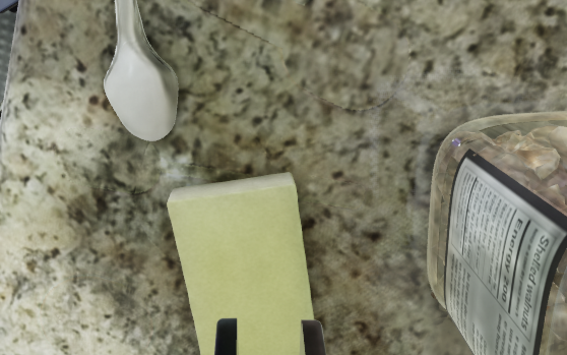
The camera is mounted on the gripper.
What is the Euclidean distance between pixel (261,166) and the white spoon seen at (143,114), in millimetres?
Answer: ~69 mm
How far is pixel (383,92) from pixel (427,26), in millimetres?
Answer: ~38 mm
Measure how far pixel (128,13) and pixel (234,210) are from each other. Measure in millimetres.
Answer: ~112 mm
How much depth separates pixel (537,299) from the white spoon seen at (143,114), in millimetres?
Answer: ~70 mm
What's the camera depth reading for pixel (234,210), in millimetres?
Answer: ~249 mm
